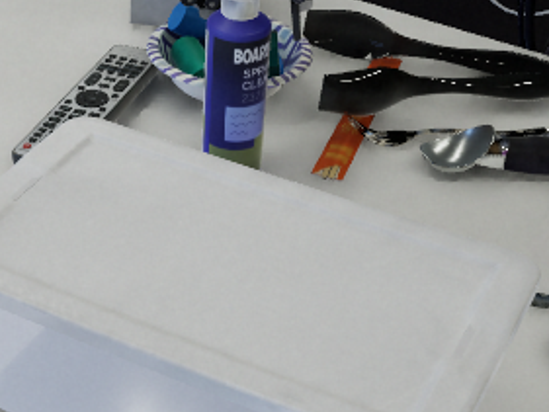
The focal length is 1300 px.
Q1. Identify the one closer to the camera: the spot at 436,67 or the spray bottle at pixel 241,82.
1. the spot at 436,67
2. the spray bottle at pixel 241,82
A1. 2

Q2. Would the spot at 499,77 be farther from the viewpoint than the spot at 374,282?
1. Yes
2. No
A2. 1

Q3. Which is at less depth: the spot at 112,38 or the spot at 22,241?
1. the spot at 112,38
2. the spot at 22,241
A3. 2

